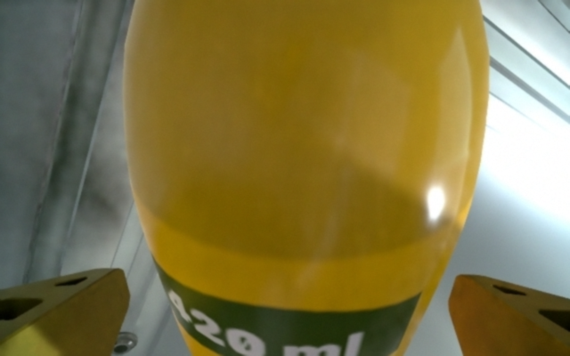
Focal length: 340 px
Let me know whether the point at (19, 187) is farther from the camera than 2 inches.
Answer:
Yes.
Depth check: which is nearer the camera, the point at (335, 160) or the point at (11, 45)?
Answer:
point at (335, 160)
Say which is more distant from the camera: the point at (36, 258) or the point at (2, 63).
Answer:
point at (36, 258)
How far into the scene is the point at (67, 70), counting from the camera, in inches?
Answer:
3.2
What depth would a depth sensor at the camera report for the point at (9, 110), in inches?
Answer:
3.2
